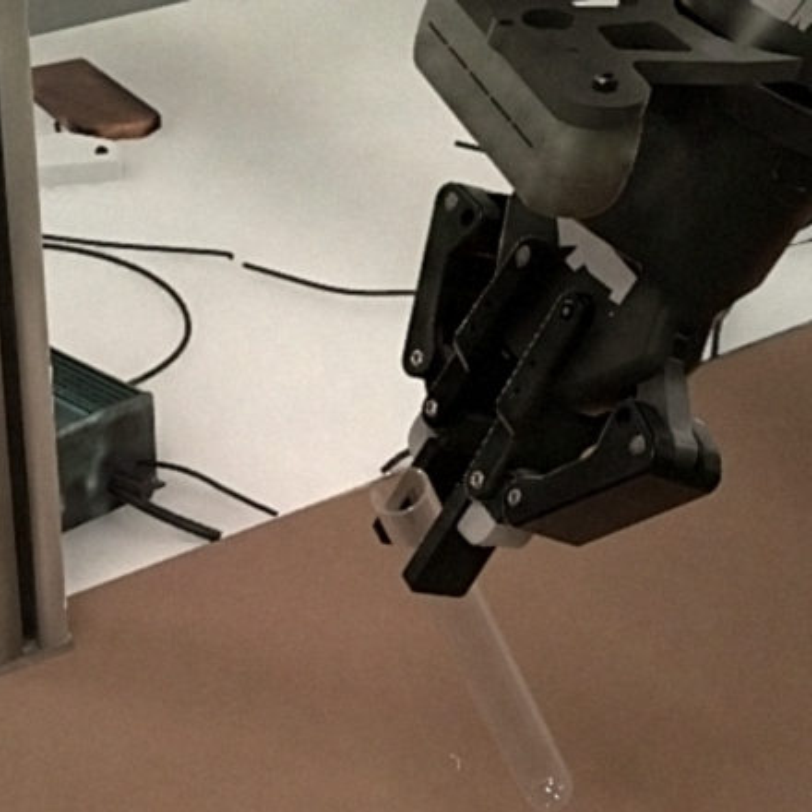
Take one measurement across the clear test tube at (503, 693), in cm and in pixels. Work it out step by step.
True span ≈ 1.7 cm
Edge pixels: (478, 707), (525, 683)
Span in pixels = √((525 - 478)² + (707 - 683)²) = 53 px
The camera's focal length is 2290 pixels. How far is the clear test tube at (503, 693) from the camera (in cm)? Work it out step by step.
Distance from the camera = focal length × true span / span in pixels = 2290 × 1.7 / 53 = 73.5 cm
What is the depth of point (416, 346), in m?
0.683
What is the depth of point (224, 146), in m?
1.642
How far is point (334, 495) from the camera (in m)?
1.200
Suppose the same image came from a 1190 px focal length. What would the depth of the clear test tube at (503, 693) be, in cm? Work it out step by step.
Distance from the camera = focal length × true span / span in pixels = 1190 × 1.7 / 53 = 38.2 cm
